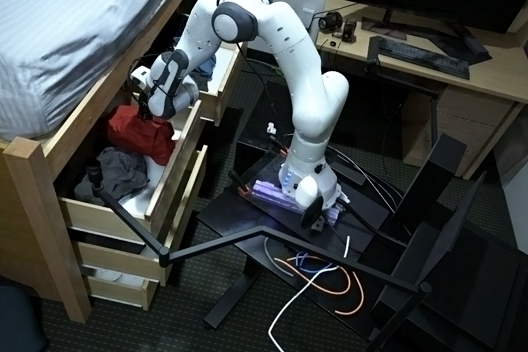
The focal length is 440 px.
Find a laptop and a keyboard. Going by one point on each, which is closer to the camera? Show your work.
Laptop: at (484, 268), depth ≈ 135.2 cm
Keyboard: at (402, 50), depth ≈ 228.2 cm
Comparison: 135.2 < 228.2
Answer: laptop
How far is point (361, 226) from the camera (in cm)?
149.6
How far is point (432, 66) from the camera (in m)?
2.26
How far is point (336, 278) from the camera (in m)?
1.36
